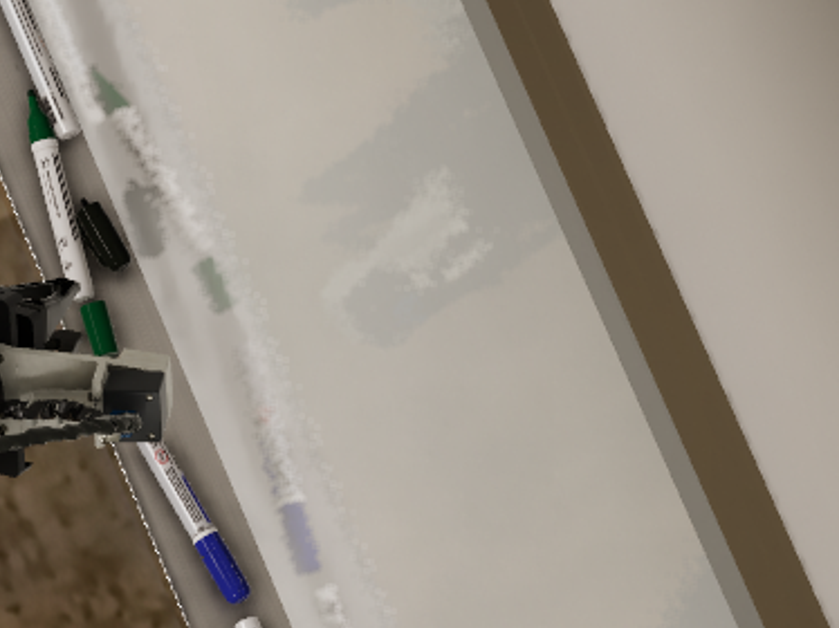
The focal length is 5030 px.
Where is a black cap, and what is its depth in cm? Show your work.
Pixel: (108, 250)
Opposite edges: (80, 200), (120, 270)
Size in the image = sqrt((120 - 80)**2 + (270 - 200)**2) = 81 px
Physical size ~ 4.9 cm
Depth = focal length * physical size / size in the image = 5030 * 4.9 / 81 = 304.3 cm
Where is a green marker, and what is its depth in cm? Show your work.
Pixel: (48, 173)
Opposite edges: (30, 90), (82, 300)
Size in the image = sqrt((82 - 30)**2 + (300 - 90)**2) = 216 px
Physical size ~ 13.1 cm
Depth = focal length * physical size / size in the image = 5030 * 13.1 / 216 = 305.1 cm
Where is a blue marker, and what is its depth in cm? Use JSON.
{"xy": [187, 512], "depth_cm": 288.8}
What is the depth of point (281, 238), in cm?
232.3
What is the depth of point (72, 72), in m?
2.88
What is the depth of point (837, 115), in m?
1.40
